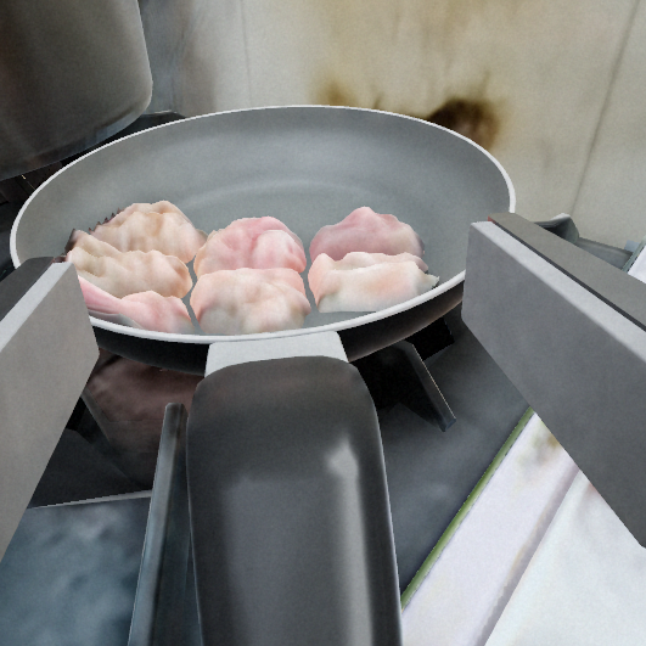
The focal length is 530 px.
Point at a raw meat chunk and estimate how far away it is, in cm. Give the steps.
Location: (358, 271)
Edges: (309, 283), (438, 279)
Size in pixels = sqrt((438 - 309)^2 + (283 - 279)^2) = 129 px
True size: about 4.8 cm
Depth = focal length * true size / size in pixels = 530 * 4.8 / 129 = 19.7 cm
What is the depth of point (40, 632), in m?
0.14
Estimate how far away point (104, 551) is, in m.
0.16
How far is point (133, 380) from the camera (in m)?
0.22
